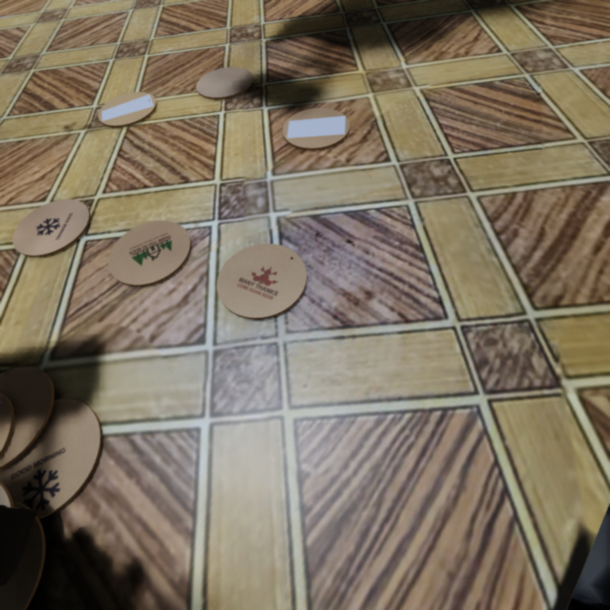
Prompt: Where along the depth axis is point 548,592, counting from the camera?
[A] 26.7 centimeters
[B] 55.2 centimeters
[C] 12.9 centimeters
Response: C

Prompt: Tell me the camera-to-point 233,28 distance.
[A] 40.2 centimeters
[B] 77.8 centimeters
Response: A

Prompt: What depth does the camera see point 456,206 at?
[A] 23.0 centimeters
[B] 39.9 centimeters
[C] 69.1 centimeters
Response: A

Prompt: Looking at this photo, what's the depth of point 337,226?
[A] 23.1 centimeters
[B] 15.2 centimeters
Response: A

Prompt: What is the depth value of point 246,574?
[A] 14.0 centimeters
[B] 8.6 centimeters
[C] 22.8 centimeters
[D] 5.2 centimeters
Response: A

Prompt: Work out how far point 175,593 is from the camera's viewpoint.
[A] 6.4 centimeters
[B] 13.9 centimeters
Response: B

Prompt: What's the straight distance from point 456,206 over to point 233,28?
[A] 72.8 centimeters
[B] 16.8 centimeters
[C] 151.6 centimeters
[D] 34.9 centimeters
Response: D

